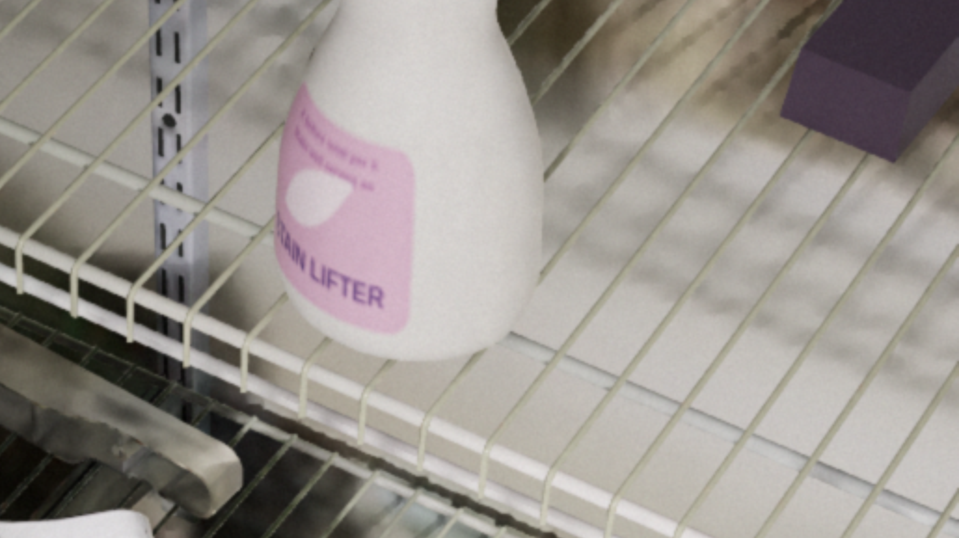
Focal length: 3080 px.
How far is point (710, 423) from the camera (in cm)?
110.1
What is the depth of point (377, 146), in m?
1.052
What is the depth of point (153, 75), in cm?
151.9
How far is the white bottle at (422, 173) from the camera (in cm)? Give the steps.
Physical size ≈ 9.4 cm
Opposite edges: (277, 173), (543, 173)
Apparent size = 543 - 277 = 266 px
Distance from the camera = focal length * physical size / apparent size = 3080 * 9.4 / 266 = 108.8 cm
